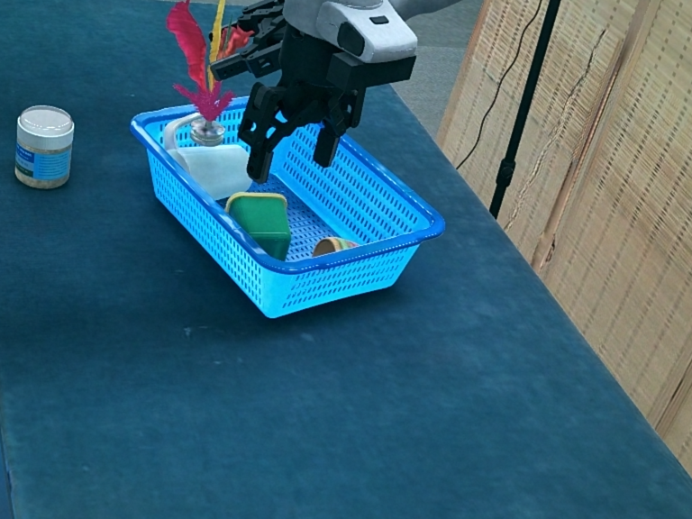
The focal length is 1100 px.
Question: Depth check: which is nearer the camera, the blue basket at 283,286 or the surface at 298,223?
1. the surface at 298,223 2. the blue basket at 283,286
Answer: 2

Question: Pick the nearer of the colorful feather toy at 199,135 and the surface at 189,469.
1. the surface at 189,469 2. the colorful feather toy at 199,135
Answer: 1

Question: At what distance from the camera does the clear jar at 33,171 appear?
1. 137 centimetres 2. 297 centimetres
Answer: 1

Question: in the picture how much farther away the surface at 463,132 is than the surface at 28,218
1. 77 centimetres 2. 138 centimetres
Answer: 2

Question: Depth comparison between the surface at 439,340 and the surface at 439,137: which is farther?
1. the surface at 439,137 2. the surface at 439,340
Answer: 1

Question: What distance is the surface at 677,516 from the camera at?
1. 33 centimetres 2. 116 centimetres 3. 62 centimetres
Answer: 2

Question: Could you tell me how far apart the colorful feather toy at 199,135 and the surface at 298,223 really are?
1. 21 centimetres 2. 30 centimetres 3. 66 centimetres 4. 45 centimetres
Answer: 1

